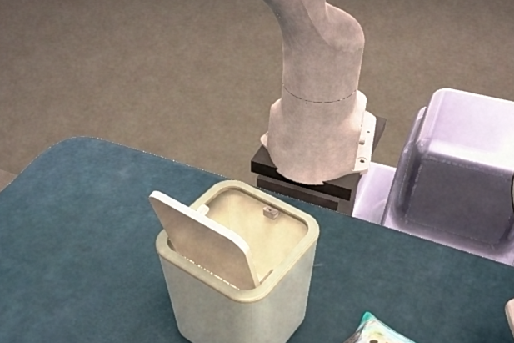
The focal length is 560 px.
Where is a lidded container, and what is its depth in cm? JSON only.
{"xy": [257, 292], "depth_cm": 54.3}
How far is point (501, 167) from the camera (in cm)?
88.7
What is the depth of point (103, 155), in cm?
95.4
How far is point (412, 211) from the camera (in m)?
1.012
